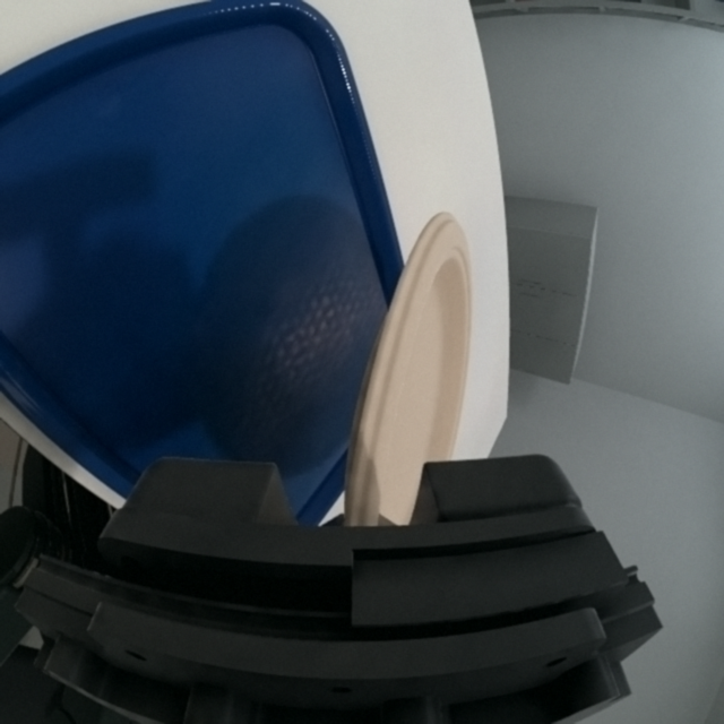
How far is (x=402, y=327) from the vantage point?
10.4cm

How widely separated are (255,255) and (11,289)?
15.3 cm

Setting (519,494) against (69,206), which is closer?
(519,494)

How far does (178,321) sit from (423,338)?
14.4 centimetres

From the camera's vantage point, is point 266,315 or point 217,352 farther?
point 266,315

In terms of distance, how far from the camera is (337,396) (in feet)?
1.125

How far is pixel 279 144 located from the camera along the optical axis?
8.51 inches

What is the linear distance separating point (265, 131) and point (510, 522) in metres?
0.252

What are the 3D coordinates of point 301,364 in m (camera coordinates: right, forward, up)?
(-0.049, 0.293, -0.002)

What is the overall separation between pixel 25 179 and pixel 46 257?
4.1 cm

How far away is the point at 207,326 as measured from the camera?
0.215 meters

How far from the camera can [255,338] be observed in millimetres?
249

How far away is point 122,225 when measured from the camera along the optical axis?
0.154 m

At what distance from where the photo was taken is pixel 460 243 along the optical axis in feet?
0.581

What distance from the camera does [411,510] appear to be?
0.245 metres

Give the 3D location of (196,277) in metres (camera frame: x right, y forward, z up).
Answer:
(-0.098, 0.200, 0.050)

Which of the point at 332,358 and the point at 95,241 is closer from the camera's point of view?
the point at 95,241
